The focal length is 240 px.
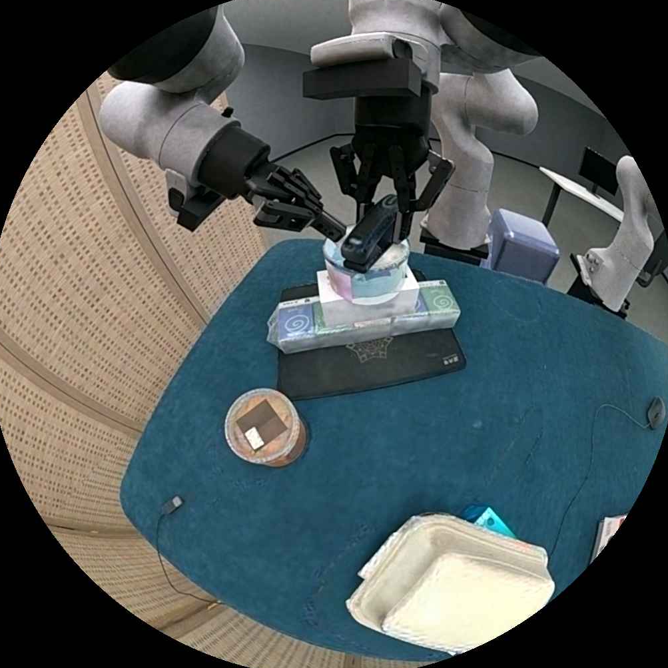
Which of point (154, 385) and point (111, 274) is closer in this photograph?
point (111, 274)

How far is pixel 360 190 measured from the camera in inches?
8.73

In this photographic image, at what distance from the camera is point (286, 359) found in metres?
0.354

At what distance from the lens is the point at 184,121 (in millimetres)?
126

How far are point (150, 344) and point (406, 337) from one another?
0.772m

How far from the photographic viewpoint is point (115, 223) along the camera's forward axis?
39.0 centimetres

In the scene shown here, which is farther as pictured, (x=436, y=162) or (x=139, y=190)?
(x=139, y=190)

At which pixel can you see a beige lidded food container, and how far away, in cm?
(410, 584), 9.7 cm

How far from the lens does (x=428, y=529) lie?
142 millimetres

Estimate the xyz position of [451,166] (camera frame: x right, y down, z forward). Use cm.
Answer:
(10.3, -14.6, 15.4)

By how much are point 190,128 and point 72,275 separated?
0.570 m

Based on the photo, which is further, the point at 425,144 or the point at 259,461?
the point at 259,461

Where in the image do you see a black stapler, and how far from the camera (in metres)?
[374,238], 0.217 metres

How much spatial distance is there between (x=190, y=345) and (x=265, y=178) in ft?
2.565

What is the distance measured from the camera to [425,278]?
0.427 meters

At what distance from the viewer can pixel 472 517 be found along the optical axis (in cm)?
16.9

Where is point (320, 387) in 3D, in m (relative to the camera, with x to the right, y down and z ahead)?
(-0.018, 0.074, 0.322)

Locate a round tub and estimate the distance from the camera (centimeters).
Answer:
(357, 286), 25.8 centimeters

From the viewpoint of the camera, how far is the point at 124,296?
497 mm

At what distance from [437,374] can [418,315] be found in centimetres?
8.9
